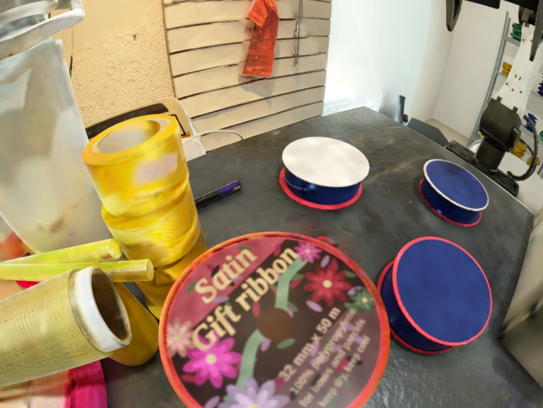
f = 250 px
Input: Given the blue spool at (459, 205) and the gold film roll at (34, 343), return the one farther from the camera.
(A) the blue spool
(B) the gold film roll
Output: (A) the blue spool
Input: dist the spot at (305, 297) to the blue spool at (459, 205)?
(A) 12.1 cm
(B) 22.3 cm
Output: (B) 22.3 cm
Input: the camera and the yellow roll at (141, 150) more than 5.7 cm apart?
(A) No
(B) Yes
Output: (B) Yes
Input: I'd like the distance from the camera to the spot at (305, 297).
(A) 5.4 cm
(B) 10.2 cm
Output: (B) 10.2 cm
Input: distance the yellow roll at (141, 150) and the gold film roll at (34, 343)
(A) 18.5 cm
(B) 9.1 cm
Output: (B) 9.1 cm
Input: Which is the more distant of the spot at (342, 165) and the spot at (42, 127)?
(A) the spot at (42, 127)
(B) the spot at (342, 165)
Output: (B) the spot at (342, 165)
